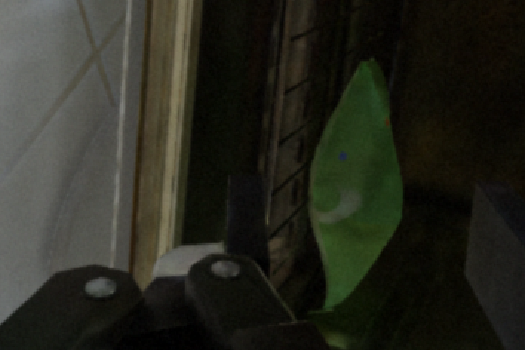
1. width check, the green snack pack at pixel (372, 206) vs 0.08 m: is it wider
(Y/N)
N.
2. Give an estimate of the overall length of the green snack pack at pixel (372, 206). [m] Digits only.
0.088
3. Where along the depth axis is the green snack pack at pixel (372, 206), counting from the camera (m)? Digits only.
0.320
